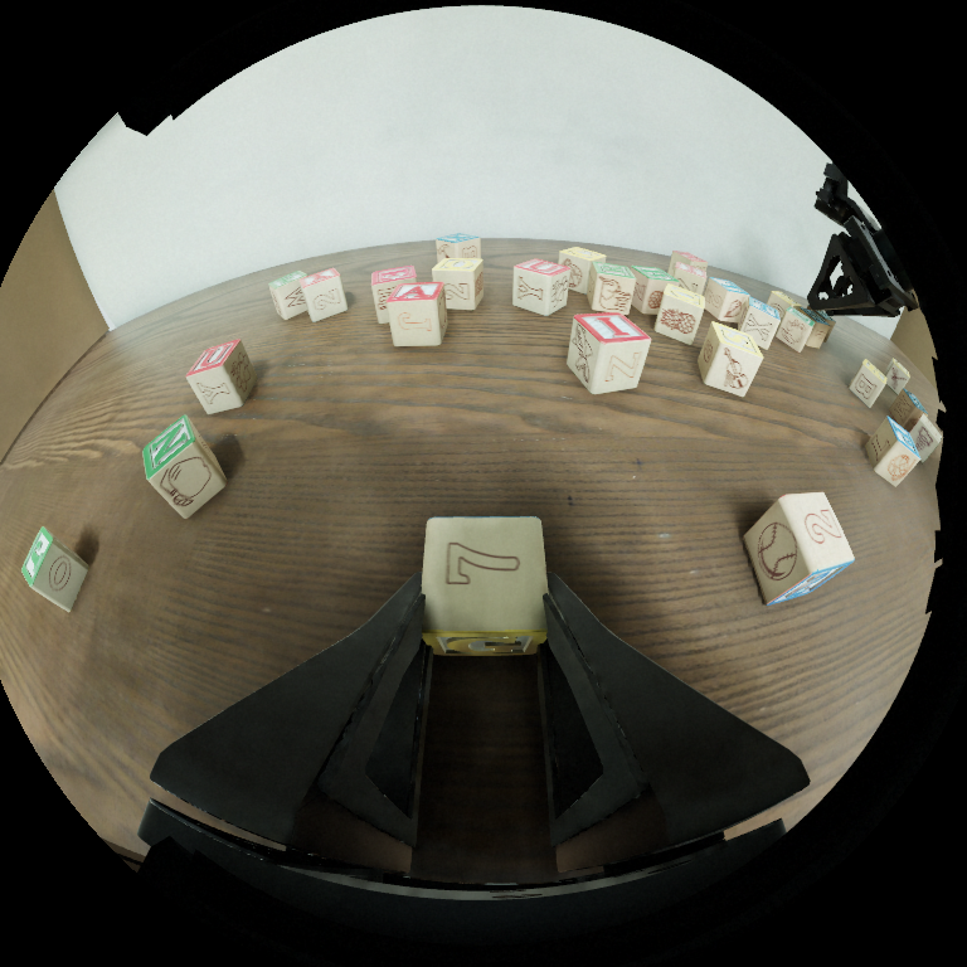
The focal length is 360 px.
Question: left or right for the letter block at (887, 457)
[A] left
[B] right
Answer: B

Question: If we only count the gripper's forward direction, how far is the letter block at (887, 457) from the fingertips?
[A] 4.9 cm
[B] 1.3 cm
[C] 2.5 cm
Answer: A

